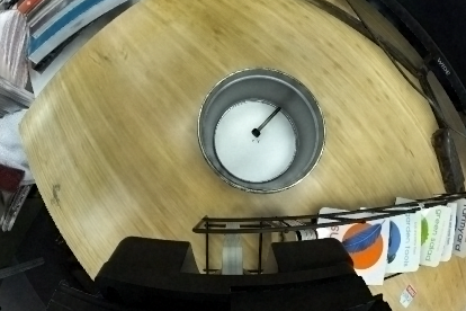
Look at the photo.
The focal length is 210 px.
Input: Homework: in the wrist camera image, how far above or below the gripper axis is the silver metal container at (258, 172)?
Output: up 4.2 cm
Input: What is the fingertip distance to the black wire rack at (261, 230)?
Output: 4.4 cm
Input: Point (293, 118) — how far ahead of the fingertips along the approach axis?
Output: 12.3 cm
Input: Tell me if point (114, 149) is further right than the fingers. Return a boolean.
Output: false
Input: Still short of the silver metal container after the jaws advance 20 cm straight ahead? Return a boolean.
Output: false
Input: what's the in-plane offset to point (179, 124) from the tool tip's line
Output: left 6.8 cm, up 8.8 cm
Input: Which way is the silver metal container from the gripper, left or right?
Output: right
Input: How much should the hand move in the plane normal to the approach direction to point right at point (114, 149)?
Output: left 16.3 cm, up 6.1 cm
